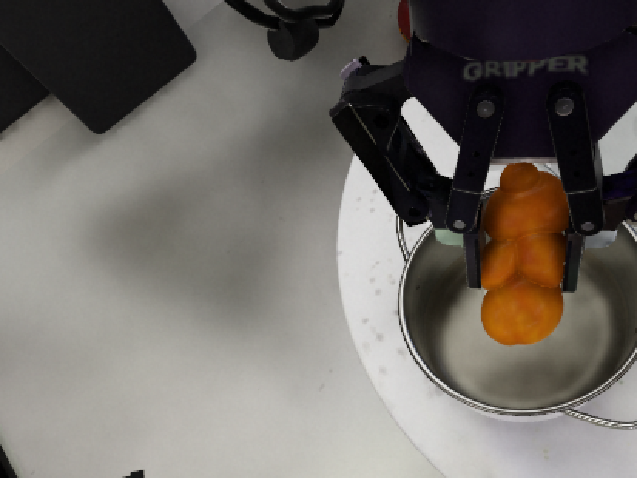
<question>How far is the orange bread seen at [534, 306] from me, looking through this camera?
A. 267.3 centimetres
B. 58.4 centimetres
C. 27.3 centimetres
D. 125.0 centimetres</question>
<answer>C. 27.3 centimetres</answer>
<question>Need depth of pixel [421, 76] from the camera.
A. 12.8 centimetres
B. 22.3 centimetres
C. 38.8 centimetres</question>
<answer>B. 22.3 centimetres</answer>
<question>Which is at less depth: pixel [97, 369] or pixel [602, 440]?
A. pixel [97, 369]
B. pixel [602, 440]</question>
<answer>B. pixel [602, 440]</answer>
<question>Camera distance of pixel [367, 195]?
A. 27.2 centimetres
B. 16.4 centimetres
C. 45.2 centimetres</question>
<answer>C. 45.2 centimetres</answer>
<question>Need the closer of pixel [202, 336] and pixel [441, 28] to the camera.
A. pixel [441, 28]
B. pixel [202, 336]</question>
<answer>A. pixel [441, 28]</answer>
<question>Give me the depth of pixel [43, 472].
A. 108.0 centimetres
B. 70.3 centimetres</question>
<answer>A. 108.0 centimetres</answer>
<question>Could you tell me how far apart pixel [367, 195] and the orange bread seen at [534, 306] really are?
A. 10.9 centimetres
B. 35.6 centimetres
C. 19.7 centimetres
D. 6.1 centimetres</question>
<answer>C. 19.7 centimetres</answer>
